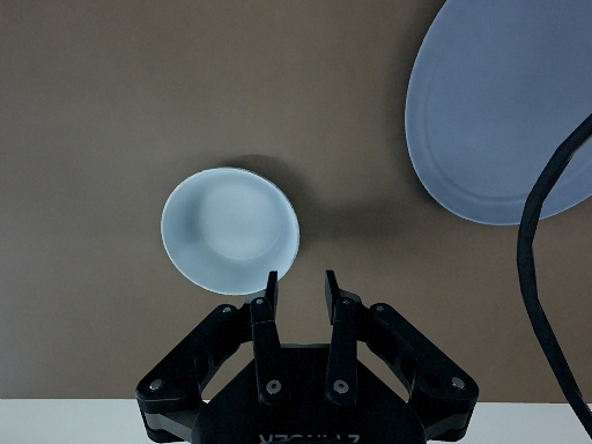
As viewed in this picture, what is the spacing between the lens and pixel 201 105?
0.711 feet

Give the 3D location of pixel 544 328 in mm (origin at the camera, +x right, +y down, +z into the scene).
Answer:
(94, 40, 92)

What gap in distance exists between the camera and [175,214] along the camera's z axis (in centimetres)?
22.0

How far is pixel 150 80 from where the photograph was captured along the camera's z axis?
20.9 cm

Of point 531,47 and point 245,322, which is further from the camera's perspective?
point 531,47

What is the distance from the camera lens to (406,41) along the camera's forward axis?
0.204 meters

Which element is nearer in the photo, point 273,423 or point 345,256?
point 273,423

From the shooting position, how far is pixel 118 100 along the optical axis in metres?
0.214

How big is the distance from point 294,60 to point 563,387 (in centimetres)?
25.0

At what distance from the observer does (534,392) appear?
34.7 centimetres

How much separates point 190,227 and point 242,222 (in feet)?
0.169

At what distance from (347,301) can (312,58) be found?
0.647 feet

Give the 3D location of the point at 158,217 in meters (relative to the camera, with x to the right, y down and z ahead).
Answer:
(-0.141, -0.004, 0.250)

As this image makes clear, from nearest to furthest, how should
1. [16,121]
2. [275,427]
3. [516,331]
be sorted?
[275,427]
[16,121]
[516,331]

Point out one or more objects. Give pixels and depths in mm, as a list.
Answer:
- bowl [248,214]: 246 mm

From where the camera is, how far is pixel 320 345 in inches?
4.69

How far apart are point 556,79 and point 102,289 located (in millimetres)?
495

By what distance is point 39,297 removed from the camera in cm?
27.9
